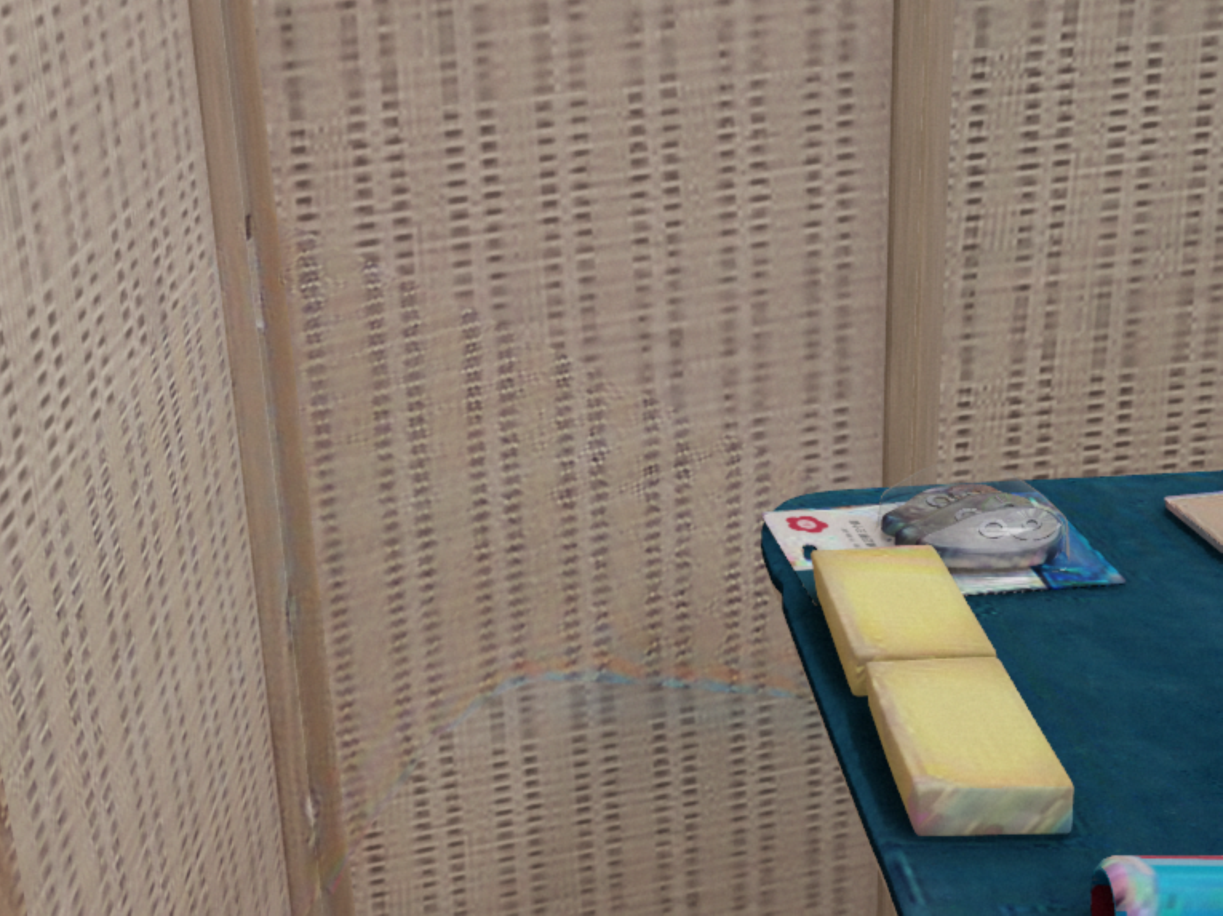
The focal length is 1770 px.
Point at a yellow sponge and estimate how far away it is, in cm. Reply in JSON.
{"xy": [1001, 779], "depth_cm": 77.5}
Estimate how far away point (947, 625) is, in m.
0.90
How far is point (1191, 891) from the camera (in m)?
0.67
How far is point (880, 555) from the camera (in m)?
0.97
